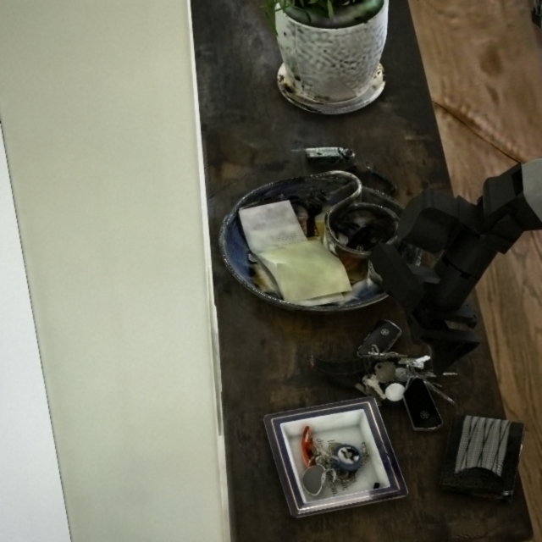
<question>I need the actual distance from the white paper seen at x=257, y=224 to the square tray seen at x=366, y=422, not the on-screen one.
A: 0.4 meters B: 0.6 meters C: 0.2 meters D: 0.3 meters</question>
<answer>A</answer>
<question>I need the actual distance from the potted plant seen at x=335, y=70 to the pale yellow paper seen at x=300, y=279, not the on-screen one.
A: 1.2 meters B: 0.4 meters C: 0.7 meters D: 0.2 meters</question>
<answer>B</answer>
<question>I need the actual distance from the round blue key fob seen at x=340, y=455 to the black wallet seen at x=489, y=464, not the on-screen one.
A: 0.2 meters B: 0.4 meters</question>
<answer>A</answer>
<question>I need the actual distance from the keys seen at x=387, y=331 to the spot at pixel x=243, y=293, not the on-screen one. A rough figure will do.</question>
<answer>0.2 meters</answer>
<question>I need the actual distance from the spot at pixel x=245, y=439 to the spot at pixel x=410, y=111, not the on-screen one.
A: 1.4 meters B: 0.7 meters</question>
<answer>B</answer>
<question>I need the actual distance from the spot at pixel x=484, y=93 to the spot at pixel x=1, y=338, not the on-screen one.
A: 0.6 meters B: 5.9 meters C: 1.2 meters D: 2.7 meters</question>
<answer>D</answer>
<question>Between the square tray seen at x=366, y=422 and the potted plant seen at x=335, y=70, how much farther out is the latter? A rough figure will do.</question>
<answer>0.4 meters</answer>
